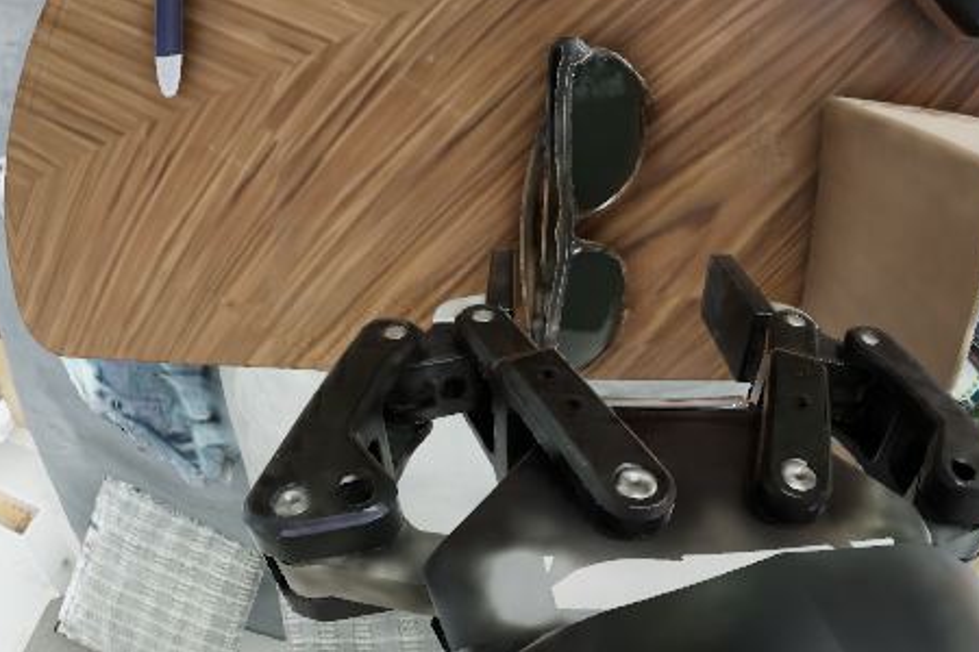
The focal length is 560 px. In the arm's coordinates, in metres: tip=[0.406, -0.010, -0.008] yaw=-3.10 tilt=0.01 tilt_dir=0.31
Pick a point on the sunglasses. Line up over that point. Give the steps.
Sunglasses: pixel (584, 281)
Going straight down, the gripper lands at: (589, 212)
Gap right in the picture ~ -0.004 m
Gap up in the picture ~ -0.019 m
Picture right, in the arm's axes = (cos(yaw), sin(yaw)) = (cos(-3.10), sin(-3.10)) = (-0.999, -0.042)
Picture up, in the arm's axes = (-sin(yaw), cos(yaw)) = (0.042, -0.999)
Move = gap right * picture right + gap up * picture up = -0.004 * (-0.999, -0.042) + (-0.019) * (0.042, -0.999) = (0.003, 0.019) m
Goal = tip + move = (0.406, -0.010) + (0.003, 0.019) = (0.409, 0.009) m
Distance to move = sqrt(0.003**2 + 0.019**2) = 0.019 m
Lined up already (within 0.02 m)? 0.019 < 0.02, so yes
